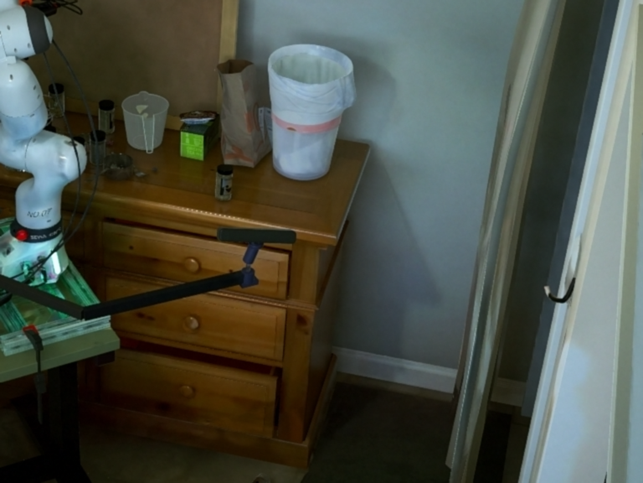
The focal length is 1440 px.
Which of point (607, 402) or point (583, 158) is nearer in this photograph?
point (607, 402)

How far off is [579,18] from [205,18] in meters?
1.03

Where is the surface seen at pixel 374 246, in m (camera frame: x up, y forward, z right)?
(-0.017, 4.487, 0.165)

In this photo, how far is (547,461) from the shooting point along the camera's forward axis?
2.85 meters

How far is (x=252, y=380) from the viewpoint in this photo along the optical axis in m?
4.18

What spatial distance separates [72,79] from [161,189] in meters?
0.51

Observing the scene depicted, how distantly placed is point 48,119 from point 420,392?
153.4 cm

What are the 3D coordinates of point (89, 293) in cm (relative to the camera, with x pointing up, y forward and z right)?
(-13.3, 365.6, -58.9)

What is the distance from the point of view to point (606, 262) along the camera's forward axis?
101.38 inches

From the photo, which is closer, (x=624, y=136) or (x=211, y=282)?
(x=624, y=136)

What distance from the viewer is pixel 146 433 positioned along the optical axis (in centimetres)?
443.0

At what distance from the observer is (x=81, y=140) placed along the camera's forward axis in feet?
13.02

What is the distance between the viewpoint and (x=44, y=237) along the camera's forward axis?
3.61 m

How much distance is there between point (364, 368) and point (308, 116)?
1136 millimetres

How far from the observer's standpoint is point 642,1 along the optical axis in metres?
2.52

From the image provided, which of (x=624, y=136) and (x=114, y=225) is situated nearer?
(x=624, y=136)

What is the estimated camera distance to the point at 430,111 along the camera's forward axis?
4191 millimetres
